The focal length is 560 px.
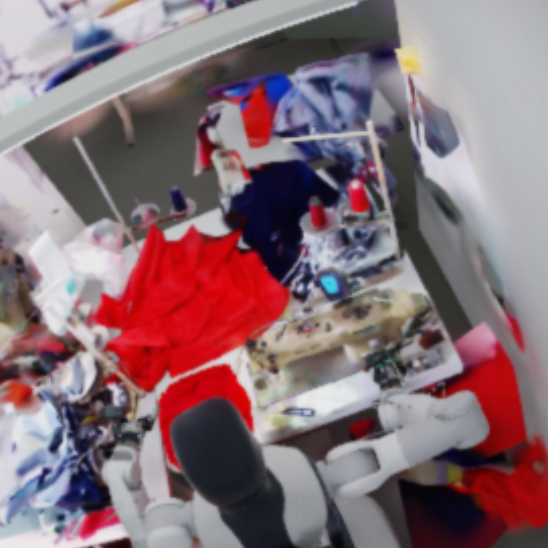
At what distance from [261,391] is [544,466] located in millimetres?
1169

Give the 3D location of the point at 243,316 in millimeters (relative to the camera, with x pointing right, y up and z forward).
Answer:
(-107, -149, 1966)

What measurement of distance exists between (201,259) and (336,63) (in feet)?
3.401

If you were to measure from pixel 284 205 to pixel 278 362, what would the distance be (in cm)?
69.8

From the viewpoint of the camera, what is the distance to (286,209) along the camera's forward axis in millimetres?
2119

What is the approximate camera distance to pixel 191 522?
1.228 metres

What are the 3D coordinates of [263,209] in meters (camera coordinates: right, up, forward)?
(-0.038, 0.247, 2.133)

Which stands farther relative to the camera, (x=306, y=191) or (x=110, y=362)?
(x=306, y=191)

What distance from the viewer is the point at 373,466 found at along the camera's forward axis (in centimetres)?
124.6

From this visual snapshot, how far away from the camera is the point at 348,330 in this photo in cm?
162.6

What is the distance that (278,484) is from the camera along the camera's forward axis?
3.794 feet

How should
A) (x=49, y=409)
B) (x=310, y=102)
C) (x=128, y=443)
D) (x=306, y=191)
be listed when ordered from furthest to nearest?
1. (x=310, y=102)
2. (x=306, y=191)
3. (x=49, y=409)
4. (x=128, y=443)

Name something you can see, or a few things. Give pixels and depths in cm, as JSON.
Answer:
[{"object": "beige sewing machine", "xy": [312, 342], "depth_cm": 164.1}, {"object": "red garments", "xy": [146, 282], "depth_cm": 195.3}]

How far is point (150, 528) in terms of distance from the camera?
1.229m

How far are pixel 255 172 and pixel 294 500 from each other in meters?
1.415

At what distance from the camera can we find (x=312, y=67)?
234.9 cm

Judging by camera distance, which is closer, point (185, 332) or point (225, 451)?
point (225, 451)

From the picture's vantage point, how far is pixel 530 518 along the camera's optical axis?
187.2cm
